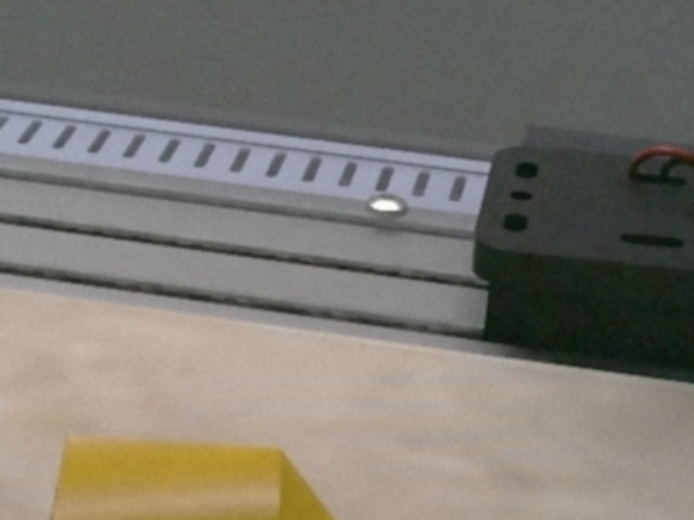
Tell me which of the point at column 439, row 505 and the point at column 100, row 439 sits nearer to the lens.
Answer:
point at column 100, row 439
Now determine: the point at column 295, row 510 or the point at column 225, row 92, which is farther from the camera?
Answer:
point at column 225, row 92
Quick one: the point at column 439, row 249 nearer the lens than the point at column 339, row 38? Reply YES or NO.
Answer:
YES
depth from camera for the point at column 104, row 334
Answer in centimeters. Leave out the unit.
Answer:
55.0
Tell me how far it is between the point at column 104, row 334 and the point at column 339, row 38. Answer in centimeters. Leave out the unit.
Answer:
24.0
